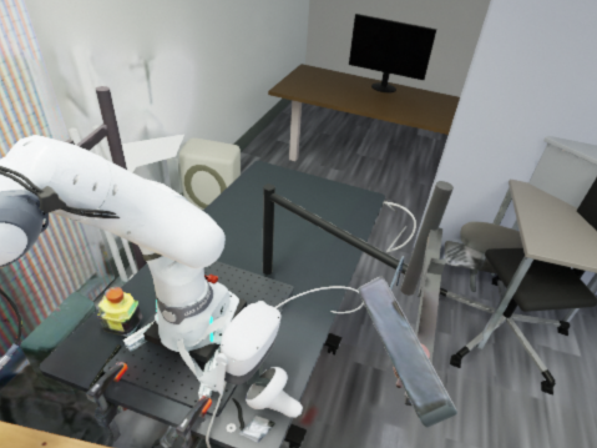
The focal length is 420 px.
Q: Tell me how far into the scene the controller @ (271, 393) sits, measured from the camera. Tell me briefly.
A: Approximately 85.0 centimetres.
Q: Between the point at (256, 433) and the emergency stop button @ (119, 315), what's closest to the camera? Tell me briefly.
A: It's the point at (256, 433).
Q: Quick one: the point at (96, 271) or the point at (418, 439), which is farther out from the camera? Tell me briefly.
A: That would be the point at (96, 271).
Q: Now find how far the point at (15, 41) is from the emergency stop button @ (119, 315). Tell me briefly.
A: About 117.2 centimetres, straight-line.
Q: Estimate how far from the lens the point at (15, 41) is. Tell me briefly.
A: Somewhere near 165.5 centimetres.
